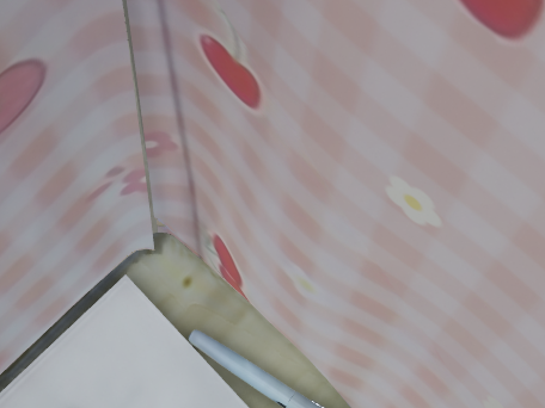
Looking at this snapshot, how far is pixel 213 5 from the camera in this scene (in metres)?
0.474

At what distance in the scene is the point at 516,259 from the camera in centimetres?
43.4

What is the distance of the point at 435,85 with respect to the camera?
384mm

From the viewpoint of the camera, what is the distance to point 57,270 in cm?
66.9

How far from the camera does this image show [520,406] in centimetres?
53.9

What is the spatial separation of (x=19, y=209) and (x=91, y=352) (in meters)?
0.216

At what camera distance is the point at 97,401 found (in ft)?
2.451

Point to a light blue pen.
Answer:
(236, 362)

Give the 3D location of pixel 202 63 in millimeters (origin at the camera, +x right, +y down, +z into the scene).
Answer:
(-33, -66, 535)

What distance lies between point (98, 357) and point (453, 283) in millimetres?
336

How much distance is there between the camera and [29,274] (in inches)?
25.16

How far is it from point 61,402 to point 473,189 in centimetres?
41.7

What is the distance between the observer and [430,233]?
1.555ft

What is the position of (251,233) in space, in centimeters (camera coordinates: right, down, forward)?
(-1.2, 1.7, 64.8)

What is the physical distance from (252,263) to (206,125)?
11.2 centimetres
